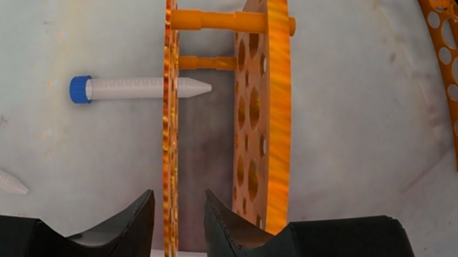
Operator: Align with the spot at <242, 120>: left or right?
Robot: right
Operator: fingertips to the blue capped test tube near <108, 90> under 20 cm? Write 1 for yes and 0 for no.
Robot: 1
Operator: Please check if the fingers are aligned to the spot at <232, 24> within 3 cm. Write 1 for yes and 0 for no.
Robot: 0
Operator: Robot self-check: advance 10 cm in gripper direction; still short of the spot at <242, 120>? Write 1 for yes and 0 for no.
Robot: 0
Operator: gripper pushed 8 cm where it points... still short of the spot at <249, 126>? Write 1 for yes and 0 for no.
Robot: 0
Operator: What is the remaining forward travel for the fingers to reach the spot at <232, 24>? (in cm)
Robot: 3.7 cm
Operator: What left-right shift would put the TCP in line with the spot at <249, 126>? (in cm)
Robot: right by 4.0 cm
